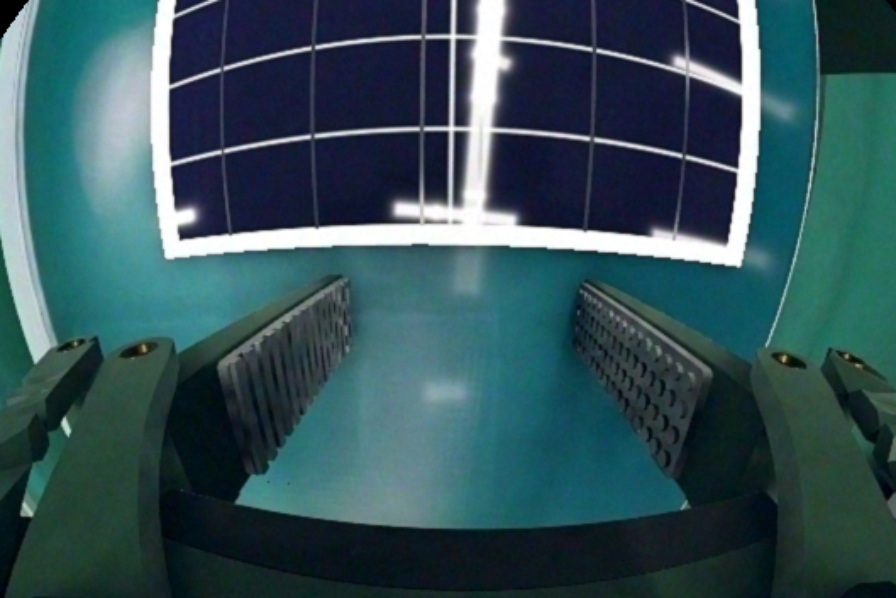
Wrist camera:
[request] In the wrist-mounted camera's picture, how far above or below the tool's aim does the surface at <636, 498> appear? Tell me briefly.
[reply] Nudge it 9.9 cm down.
[request] I need to line up with the surface at <304, 502>. How far sideways? Tell me briefly.
[reply] Best guess: 7.8 cm to the left.
[request] Along the approach direction, how far must the gripper still advance to reach the surface at <636, 498>? Tell me briefly.
[reply] 0.8 cm or so.
[request] gripper has to go right for the surface at <558, 503>? (yes/no)
[reply] Yes.
[request] What forward advance puts the fingertips level with the surface at <558, 503>? Tell me briefly.
[reply] About 0.8 cm, forward only.
[request] What is the vertical displacement of the surface at <304, 502> from the gripper axis in the gripper's own frame? Tell me briefly.
[reply] A correction of 10.0 cm down.
